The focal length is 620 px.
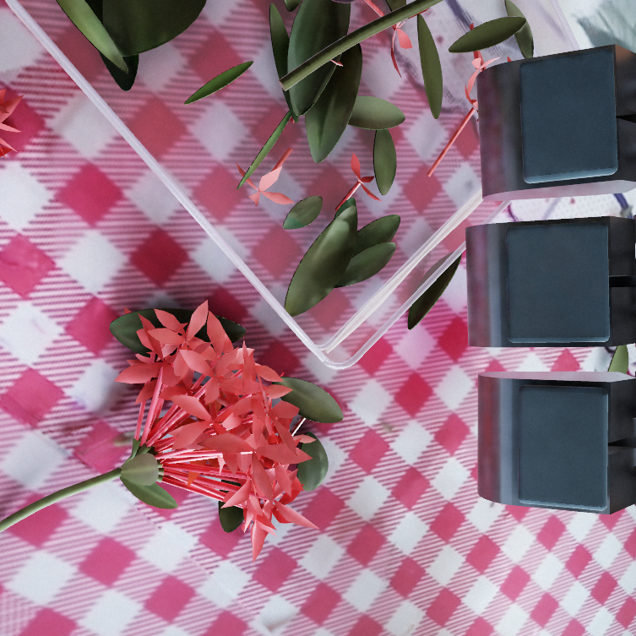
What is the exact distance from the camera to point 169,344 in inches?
5.61

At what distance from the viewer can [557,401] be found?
11.4 cm

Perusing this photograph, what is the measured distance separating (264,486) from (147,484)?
0.092ft

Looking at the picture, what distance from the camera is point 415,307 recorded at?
0.601 ft

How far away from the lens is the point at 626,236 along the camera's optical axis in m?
0.119

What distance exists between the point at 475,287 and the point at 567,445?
0.113 feet

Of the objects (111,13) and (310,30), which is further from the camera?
(310,30)

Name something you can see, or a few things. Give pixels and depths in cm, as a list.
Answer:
- green plant cutting (435,100): 12.3 cm
- red flower sprig (231,423): 13.6 cm
- green leaf cuttings (347,255): 15.9 cm

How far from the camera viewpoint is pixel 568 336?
11.5cm

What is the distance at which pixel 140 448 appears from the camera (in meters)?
0.149

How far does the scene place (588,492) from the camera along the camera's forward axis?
112 mm

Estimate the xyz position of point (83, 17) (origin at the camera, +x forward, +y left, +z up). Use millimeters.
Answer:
(125, 47, 60)

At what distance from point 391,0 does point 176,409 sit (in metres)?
0.118

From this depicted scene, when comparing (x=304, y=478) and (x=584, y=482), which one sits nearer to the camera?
(x=584, y=482)

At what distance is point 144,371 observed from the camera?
0.137 m

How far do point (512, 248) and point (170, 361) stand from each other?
0.077 meters

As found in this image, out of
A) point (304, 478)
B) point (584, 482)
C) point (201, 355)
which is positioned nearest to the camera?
point (584, 482)

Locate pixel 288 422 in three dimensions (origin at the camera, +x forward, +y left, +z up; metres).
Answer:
(0.147, 0.007, -0.025)
